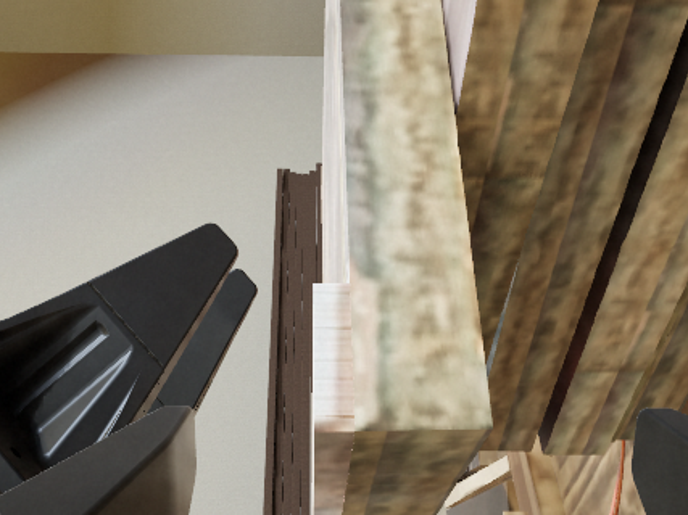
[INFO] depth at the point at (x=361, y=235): 13.4 centimeters
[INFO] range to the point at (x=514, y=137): 15.5 centimeters
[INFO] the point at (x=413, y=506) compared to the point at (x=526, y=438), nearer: the point at (x=413, y=506)
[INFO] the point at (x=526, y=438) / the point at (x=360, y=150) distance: 14.6 centimeters
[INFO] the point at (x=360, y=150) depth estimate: 14.3 centimeters
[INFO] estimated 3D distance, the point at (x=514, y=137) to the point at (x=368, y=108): 3.0 centimeters
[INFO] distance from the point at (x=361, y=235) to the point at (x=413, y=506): 6.3 centimeters
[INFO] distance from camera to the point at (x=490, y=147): 15.7 centimeters
